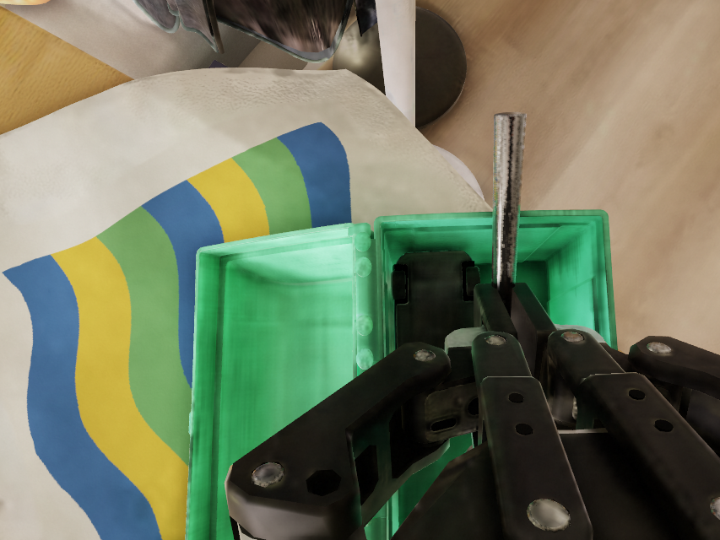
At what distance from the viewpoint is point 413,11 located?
47.2 cm

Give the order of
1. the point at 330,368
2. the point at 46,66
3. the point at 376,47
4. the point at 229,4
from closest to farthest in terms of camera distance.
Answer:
the point at 330,368, the point at 46,66, the point at 229,4, the point at 376,47

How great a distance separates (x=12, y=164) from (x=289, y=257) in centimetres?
14.1

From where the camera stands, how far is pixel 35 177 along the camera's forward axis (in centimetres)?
23.9

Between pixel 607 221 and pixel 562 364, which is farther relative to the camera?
pixel 607 221

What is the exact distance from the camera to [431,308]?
0.187m

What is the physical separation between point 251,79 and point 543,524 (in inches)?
9.62

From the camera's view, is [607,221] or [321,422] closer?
[321,422]

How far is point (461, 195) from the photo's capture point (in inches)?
9.13

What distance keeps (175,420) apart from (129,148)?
12.5 centimetres

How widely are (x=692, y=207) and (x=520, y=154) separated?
4.081 ft

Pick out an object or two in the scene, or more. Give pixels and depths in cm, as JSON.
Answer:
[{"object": "spoon", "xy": [508, 215], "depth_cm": 14.9}]

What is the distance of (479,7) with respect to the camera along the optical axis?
1.258m

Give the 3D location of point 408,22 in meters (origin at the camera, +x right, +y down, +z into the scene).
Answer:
(0.047, -0.236, 0.480)

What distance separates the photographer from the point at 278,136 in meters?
0.236

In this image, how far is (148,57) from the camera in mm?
842

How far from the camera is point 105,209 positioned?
23.4cm

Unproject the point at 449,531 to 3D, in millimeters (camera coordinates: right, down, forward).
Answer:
(14, 40, 76)
